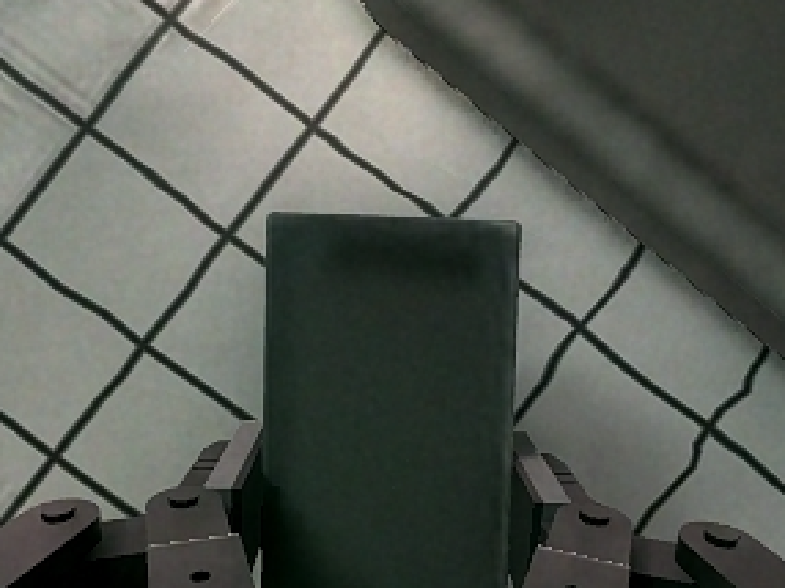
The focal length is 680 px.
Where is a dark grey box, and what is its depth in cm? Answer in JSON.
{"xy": [407, 391], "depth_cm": 13.3}
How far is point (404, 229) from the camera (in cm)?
13.3
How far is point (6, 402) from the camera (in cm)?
18.3
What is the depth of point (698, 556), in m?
0.102
